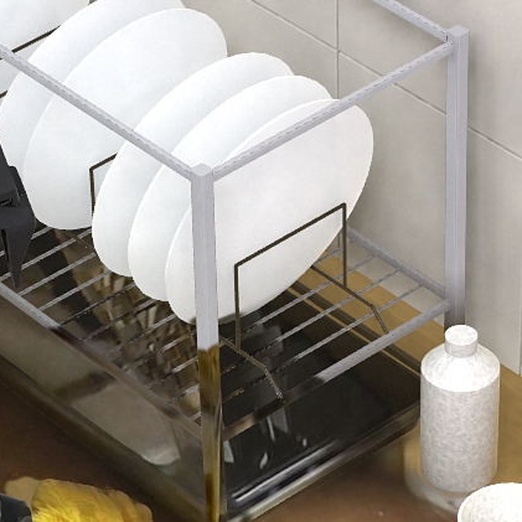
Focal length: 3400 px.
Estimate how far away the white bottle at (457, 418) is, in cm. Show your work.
Actual span ≈ 5.7 cm
Edges: (420, 418), (498, 418)
Span in pixels = 498 − 420 = 78 px
Depth = focal length × actual span / span in pixels = 3400 × 5.7 / 78 = 248.5 cm
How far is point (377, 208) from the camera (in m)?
2.624
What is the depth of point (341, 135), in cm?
243.9
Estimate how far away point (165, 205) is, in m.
2.424
